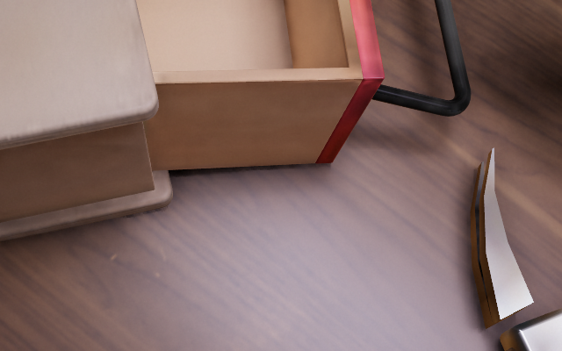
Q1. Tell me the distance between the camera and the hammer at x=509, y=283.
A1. 38.0 cm

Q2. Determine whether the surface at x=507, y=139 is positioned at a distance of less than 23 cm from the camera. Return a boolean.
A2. false

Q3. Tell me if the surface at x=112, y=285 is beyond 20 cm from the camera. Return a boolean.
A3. true

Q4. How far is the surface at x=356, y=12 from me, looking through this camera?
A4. 34.7 cm

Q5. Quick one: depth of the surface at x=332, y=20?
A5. 35.7 cm

